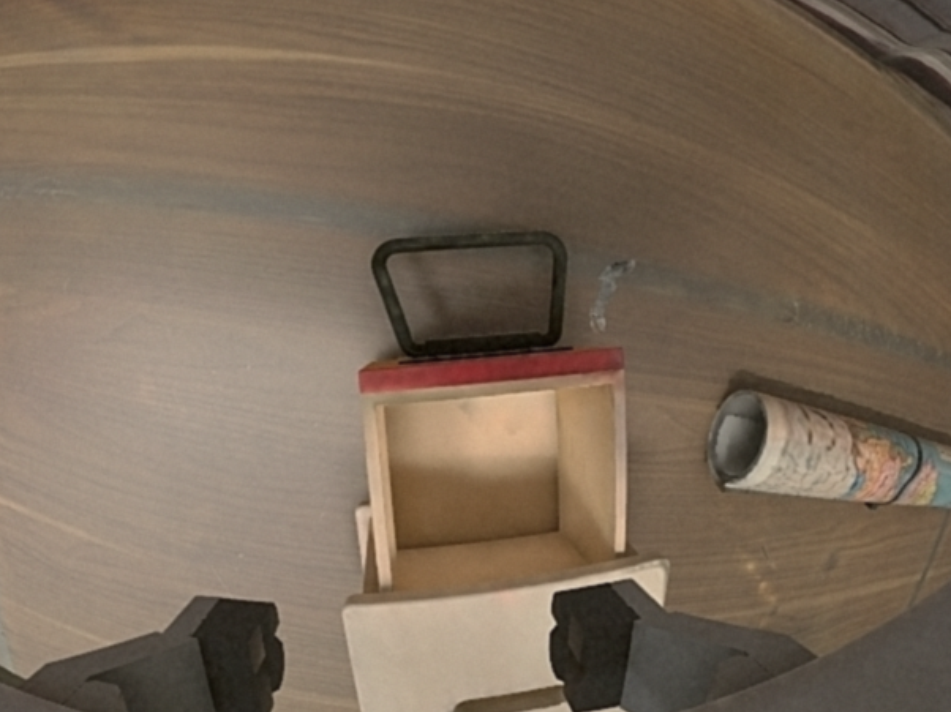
### Tell me the along-axis distance from the gripper's tips to the point at (x=275, y=322).
A) 41.2 cm
B) 10.1 cm
C) 5.0 cm
D) 20.4 cm
D

### Per the end effector's camera, does it need to go up or down to point at the point at (x=275, y=322)?
A) up
B) down
A

### How far to the side of the end effector does the rolled map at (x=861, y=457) lie?
A) right 32.5 cm
B) left 32.5 cm
A

### Where does the open drawer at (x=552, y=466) sit, left or right, with respect to the gripper?
A) left
B) right
B

